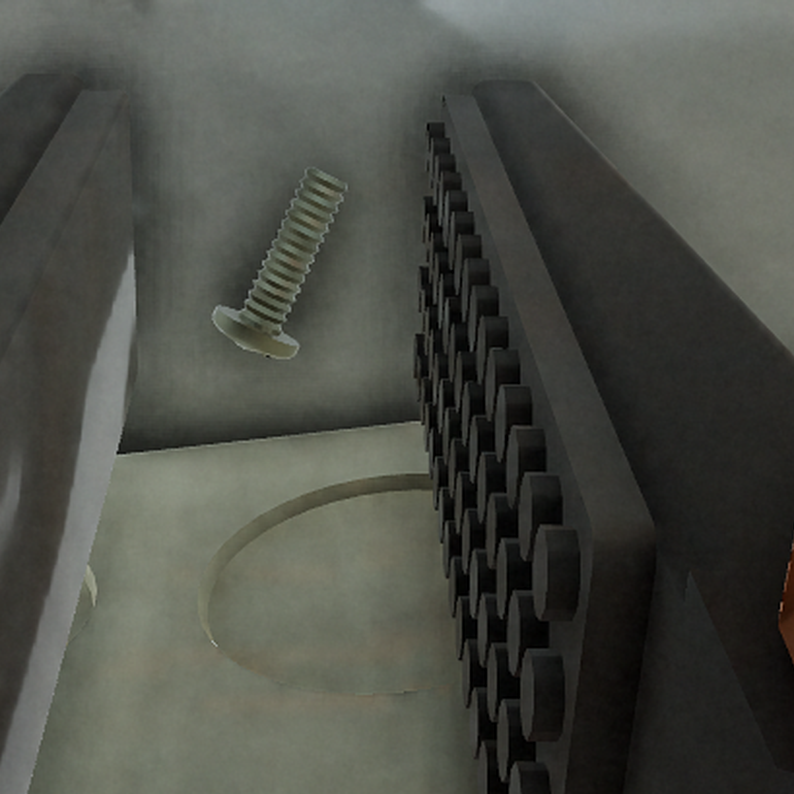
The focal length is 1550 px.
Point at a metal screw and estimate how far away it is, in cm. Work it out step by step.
Pixel: (290, 243)
Endpoints: (246, 349), (332, 177)
Size in pixels = √((332 − 246)² + (349 − 177)²) = 192 px
Actual size ≈ 1.4 cm
Distance = focal length × actual size / size in pixels = 1550 × 1.4 / 192 = 11.3 cm
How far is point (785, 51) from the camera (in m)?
0.106
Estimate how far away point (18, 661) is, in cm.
6.5
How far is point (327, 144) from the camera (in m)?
0.111
